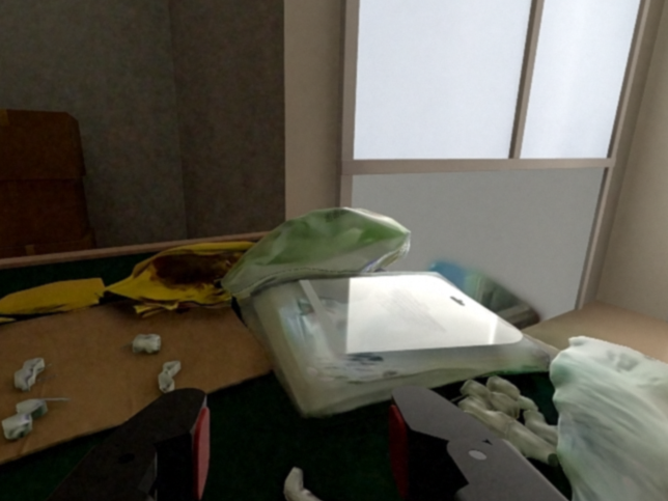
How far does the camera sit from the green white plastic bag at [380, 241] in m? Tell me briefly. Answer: The depth is 0.569m.
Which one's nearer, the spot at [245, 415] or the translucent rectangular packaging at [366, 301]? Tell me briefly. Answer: Should be the spot at [245, 415].
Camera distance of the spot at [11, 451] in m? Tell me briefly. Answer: It's about 0.202m away.
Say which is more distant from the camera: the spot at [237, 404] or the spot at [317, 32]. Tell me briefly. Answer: the spot at [317, 32]
